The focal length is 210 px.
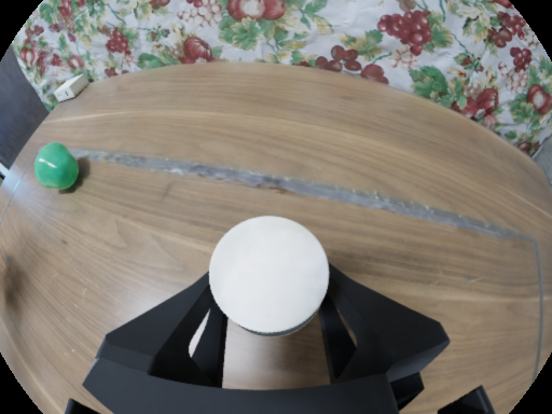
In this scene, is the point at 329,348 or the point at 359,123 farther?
the point at 359,123

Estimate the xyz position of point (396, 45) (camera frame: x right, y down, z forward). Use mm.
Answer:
(196, -263, 241)

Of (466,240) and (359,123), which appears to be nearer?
(466,240)

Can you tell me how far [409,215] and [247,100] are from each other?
0.251m

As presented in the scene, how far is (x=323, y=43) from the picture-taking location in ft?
0.930

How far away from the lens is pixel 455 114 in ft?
0.925

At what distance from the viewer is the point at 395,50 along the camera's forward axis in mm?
249

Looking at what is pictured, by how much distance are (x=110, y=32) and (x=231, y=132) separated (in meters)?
0.455

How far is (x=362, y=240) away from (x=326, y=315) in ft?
0.341

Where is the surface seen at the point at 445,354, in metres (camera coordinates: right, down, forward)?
(0.156, 0.135, 0.119)

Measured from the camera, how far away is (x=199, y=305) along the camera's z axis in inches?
2.54

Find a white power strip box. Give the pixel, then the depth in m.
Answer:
[81, 81], 0.371 m

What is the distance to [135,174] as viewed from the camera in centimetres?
21.9

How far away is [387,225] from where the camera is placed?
0.601 feet

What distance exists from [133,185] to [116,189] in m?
0.026

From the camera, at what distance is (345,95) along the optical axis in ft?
0.926

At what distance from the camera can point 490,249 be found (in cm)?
16.2

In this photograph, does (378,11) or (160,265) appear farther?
(378,11)

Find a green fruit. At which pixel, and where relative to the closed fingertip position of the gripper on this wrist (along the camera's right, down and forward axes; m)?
[56,163], offset (-0.291, -0.091, 0.063)
